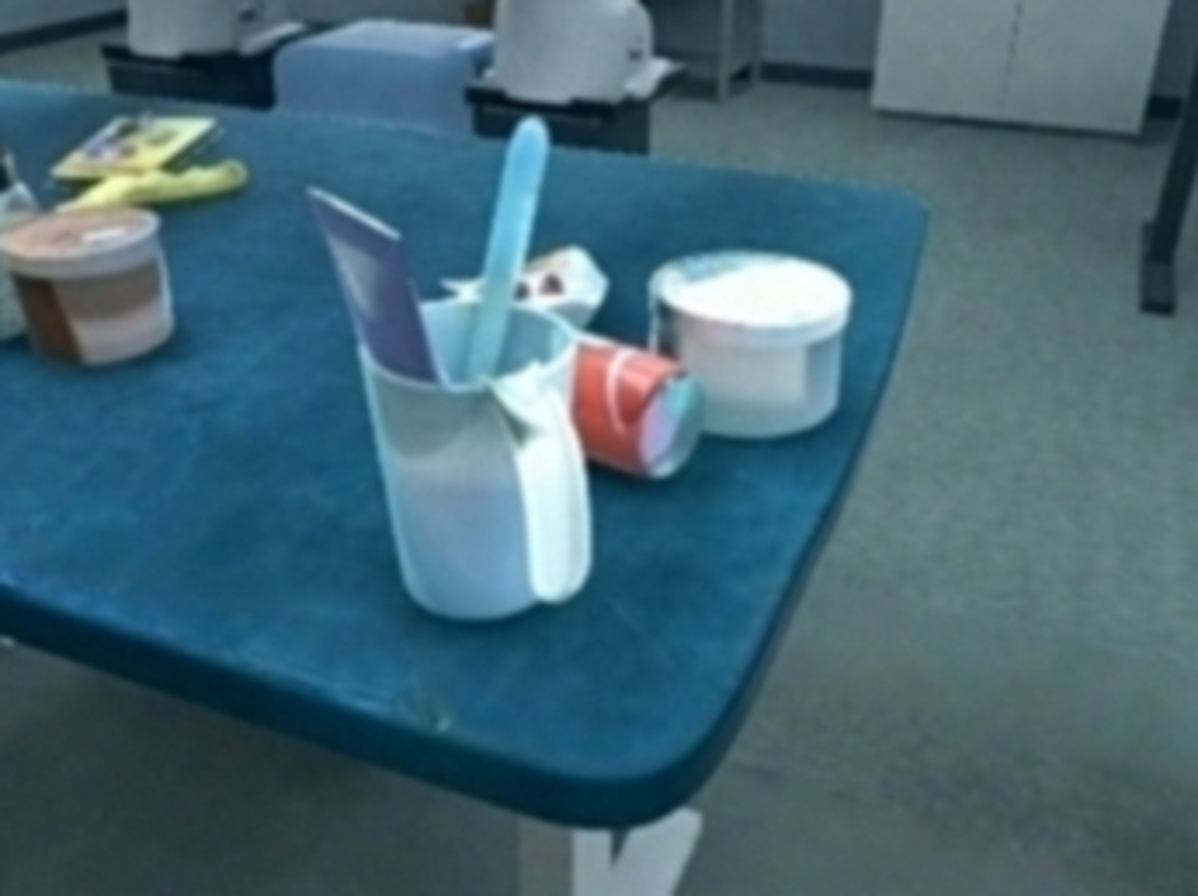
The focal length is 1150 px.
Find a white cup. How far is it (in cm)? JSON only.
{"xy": [491, 449], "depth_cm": 40.3}
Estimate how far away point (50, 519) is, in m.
0.510
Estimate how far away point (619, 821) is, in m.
0.390
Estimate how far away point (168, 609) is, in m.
0.455
